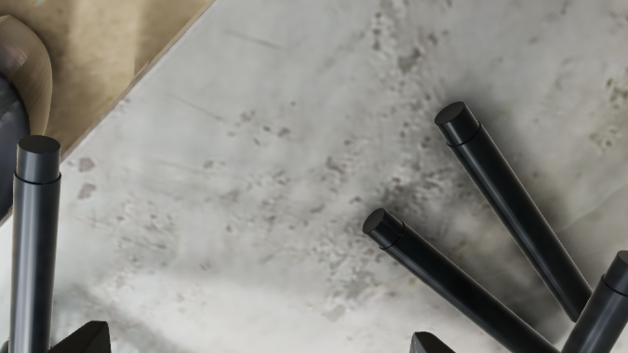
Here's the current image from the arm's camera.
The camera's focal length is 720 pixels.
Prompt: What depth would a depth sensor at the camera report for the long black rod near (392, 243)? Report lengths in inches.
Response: 13.6

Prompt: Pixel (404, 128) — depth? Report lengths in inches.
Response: 13.3

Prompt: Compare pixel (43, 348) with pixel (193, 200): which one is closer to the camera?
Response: pixel (43, 348)

